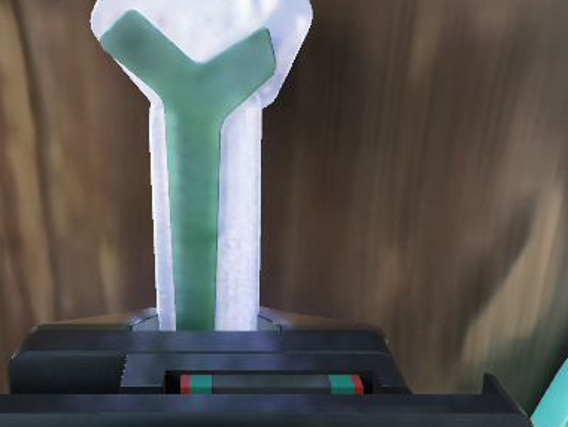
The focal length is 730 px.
> From the camera, how far is the spot at pixel (20, 418)?
1. 10.1 in
2. 6.5 in
3. 2.7 in
4. 4.2 in
4
> how much behind the spot at pixel (149, 276) is the spot at pixel (559, 354)
1. 6.4 in
2. 3.9 in
3. 2.4 in
4. 1.4 in
4
> Is the spot at pixel (436, 178) nearer the camera than the spot at pixel (322, 371), or is it the reverse?
1. the spot at pixel (436, 178)
2. the spot at pixel (322, 371)
2
> which one closer to camera, the spot at pixel (564, 408) or the spot at pixel (394, 103)?
1. the spot at pixel (564, 408)
2. the spot at pixel (394, 103)
2
> From the spot at pixel (559, 354), how far is the spot at pixel (149, 276)?
1. 5.7 in
2. 2.7 in
1
